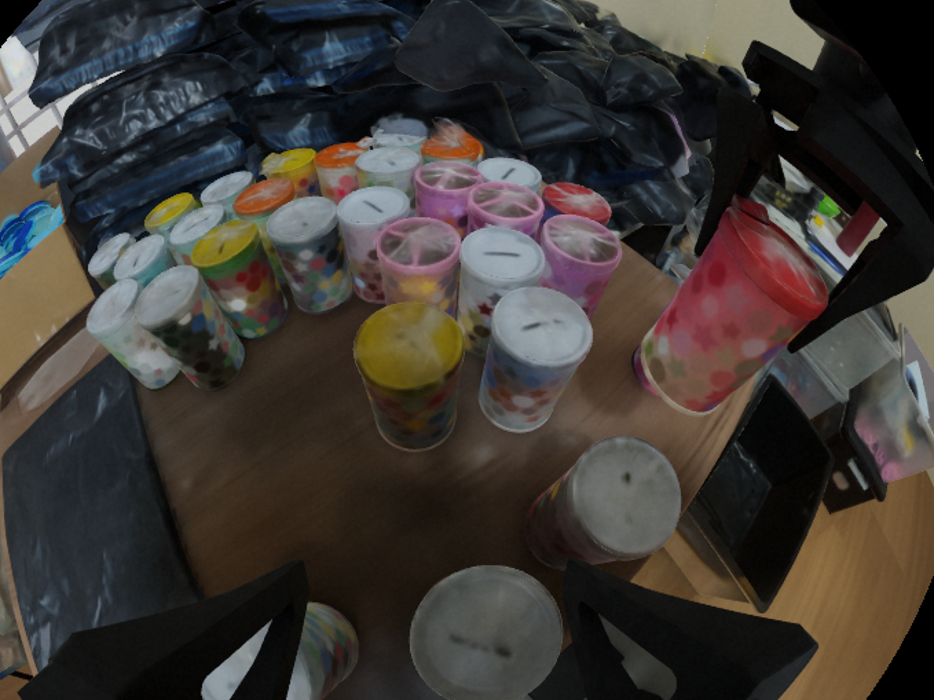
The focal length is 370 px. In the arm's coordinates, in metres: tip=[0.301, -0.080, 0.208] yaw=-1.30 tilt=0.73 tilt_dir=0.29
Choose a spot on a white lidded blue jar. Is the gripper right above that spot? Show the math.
White lidded blue jar: pixel (520, 409)
Where the gripper would land: (434, 581)
Gap right in the image ≈ 0.057 m
Gap up in the image ≈ 0.109 m
Image right, in the arm's axes = (cos(yaw), sin(yaw)) = (cos(-1.30), sin(-1.30)) = (0.267, -0.964)
Image up, in the arm's axes = (-sin(yaw), cos(yaw)) = (0.964, 0.267)
Move = gap right * image right + gap up * image up = 0.057 * (0.267, -0.964) + 0.109 * (0.964, 0.267) = (0.120, -0.026) m
Goal = tip + move = (0.301, -0.080) + (0.120, -0.026) = (0.421, -0.106) m
Distance to move = sqrt(0.120^2 + (-0.026)^2) = 0.123 m
Lined up (within 0.02 m)? 0.123 >= 0.02, so no
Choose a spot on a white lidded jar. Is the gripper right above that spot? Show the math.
White lidded jar: pixel (318, 286)
Where the gripper would land: (434, 581)
Gap right in the image ≈ -0.101 m
Gap up in the image ≈ 0.228 m
Image right, in the arm's axes = (cos(yaw), sin(yaw)) = (cos(-1.30), sin(-1.30)) = (0.267, -0.964)
Image up, in the arm's axes = (-sin(yaw), cos(yaw)) = (0.964, 0.267)
Move = gap right * image right + gap up * image up = -0.101 * (0.267, -0.964) + 0.228 * (0.964, 0.267) = (0.193, 0.158) m
Goal = tip + move = (0.301, -0.080) + (0.193, 0.158) = (0.494, 0.078) m
Distance to move = sqrt(0.193^2 + 0.158^2) = 0.249 m
Lined up (within 0.02 m)? 0.249 >= 0.02, so no
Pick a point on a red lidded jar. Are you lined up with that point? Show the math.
Red lidded jar: pixel (729, 322)
Where the gripper would land: (434, 581)
Gap right in the image ≈ 0.121 m
Gap up in the image ≈ 0.081 m
Image right, in the arm's axes = (cos(yaw), sin(yaw)) = (cos(-1.30), sin(-1.30)) = (0.267, -0.964)
Image up, in the arm's axes = (-sin(yaw), cos(yaw)) = (0.964, 0.267)
Move = gap right * image right + gap up * image up = 0.121 * (0.267, -0.964) + 0.081 * (0.964, 0.267) = (0.110, -0.095) m
Goal = tip + move = (0.301, -0.080) + (0.110, -0.095) = (0.411, -0.175) m
Distance to move = sqrt(0.110^2 + (-0.095)^2) = 0.145 m
Lined up (within 0.02 m)? 0.145 >= 0.02, so no
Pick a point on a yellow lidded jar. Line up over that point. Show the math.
Yellow lidded jar: pixel (399, 418)
Where the gripper would land: (434, 581)
Gap right in the image ≈ -0.022 m
Gap up in the image ≈ 0.094 m
Image right, in the arm's axes = (cos(yaw), sin(yaw)) = (cos(-1.30), sin(-1.30)) = (0.267, -0.964)
Image up, in the arm's axes = (-sin(yaw), cos(yaw)) = (0.964, 0.267)
Move = gap right * image right + gap up * image up = -0.022 * (0.267, -0.964) + 0.094 * (0.964, 0.267) = (0.085, 0.046) m
Goal = tip + move = (0.301, -0.080) + (0.085, 0.046) = (0.386, -0.034) m
Distance to move = sqrt(0.085^2 + 0.046^2) = 0.097 m
Already lined up (within 0.02 m)? 0.097 >= 0.02, so no
